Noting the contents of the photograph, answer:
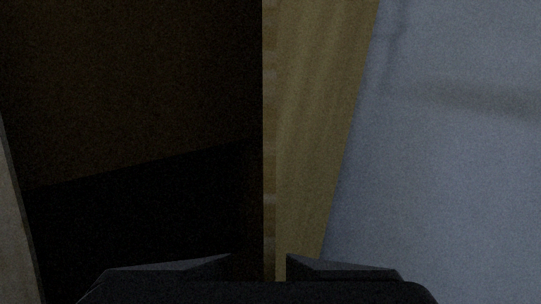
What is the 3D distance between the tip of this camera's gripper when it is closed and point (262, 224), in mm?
92

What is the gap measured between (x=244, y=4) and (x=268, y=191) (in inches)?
4.70

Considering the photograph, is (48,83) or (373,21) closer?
(48,83)

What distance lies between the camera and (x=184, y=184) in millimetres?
231

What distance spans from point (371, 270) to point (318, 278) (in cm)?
1.2

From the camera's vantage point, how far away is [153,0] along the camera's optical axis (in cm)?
16.9

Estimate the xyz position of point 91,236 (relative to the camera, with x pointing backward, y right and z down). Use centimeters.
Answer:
(-20.4, -9.0, 4.3)

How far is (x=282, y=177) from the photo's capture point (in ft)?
1.561

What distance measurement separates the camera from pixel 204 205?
0.245 meters

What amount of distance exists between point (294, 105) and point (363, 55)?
0.126 meters

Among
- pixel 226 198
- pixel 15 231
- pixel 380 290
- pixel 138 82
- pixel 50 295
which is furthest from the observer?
pixel 226 198

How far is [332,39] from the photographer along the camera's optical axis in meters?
0.469

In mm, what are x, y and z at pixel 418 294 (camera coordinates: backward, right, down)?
(-77, 28, 27)

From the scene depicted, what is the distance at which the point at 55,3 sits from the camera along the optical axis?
0.482 ft

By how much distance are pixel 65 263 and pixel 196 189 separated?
3.01 inches

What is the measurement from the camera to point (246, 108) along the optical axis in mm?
215

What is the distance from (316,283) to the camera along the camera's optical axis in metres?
0.081

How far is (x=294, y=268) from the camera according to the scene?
12.4 cm

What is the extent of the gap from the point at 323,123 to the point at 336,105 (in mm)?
29

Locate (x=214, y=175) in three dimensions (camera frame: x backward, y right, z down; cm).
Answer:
(-24.4, -3.4, 1.4)

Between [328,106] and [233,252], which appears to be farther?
[328,106]

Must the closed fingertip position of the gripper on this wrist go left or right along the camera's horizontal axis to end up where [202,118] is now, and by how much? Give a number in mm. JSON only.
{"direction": "left", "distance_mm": 29}

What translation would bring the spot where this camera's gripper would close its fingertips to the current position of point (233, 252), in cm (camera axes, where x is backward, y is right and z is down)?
(-10.9, -2.0, 2.1)

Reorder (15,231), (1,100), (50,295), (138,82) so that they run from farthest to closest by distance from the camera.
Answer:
(50,295) → (138,82) → (1,100) → (15,231)

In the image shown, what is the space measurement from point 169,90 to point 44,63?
5.1 cm

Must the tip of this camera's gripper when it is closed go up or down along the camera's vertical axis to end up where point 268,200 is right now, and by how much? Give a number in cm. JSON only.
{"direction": "up", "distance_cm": 3.3}
